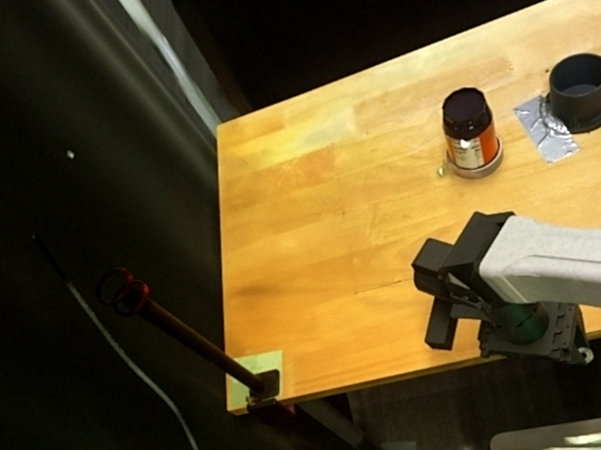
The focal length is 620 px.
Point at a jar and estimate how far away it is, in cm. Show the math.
Position in the image: (463, 122)
Opposite edges: (462, 87), (475, 169)
Apparent size = sqrt((475 - 462)^2 + (169 - 87)^2) = 83 px
True size: about 12.4 cm
Depth = focal length * true size / apparent size = 620 * 12.4 / 83 = 92.6 cm
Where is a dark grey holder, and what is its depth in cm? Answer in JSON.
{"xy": [584, 106], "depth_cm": 89.7}
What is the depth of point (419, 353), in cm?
89.1
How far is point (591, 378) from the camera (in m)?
1.589
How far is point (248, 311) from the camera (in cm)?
103.9
